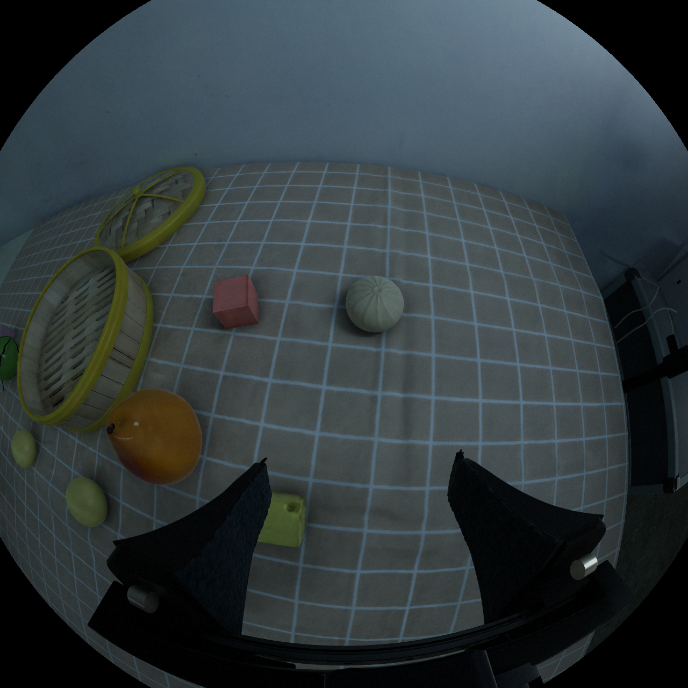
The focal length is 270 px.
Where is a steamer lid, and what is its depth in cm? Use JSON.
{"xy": [140, 228], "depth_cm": 28.2}
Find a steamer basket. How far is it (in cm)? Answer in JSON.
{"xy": [116, 307], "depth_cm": 18.9}
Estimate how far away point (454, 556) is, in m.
0.166
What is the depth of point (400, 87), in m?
0.234
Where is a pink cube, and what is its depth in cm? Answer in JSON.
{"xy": [228, 292], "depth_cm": 22.4}
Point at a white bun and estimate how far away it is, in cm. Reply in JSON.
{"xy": [364, 305], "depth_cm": 21.9}
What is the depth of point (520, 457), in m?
0.200
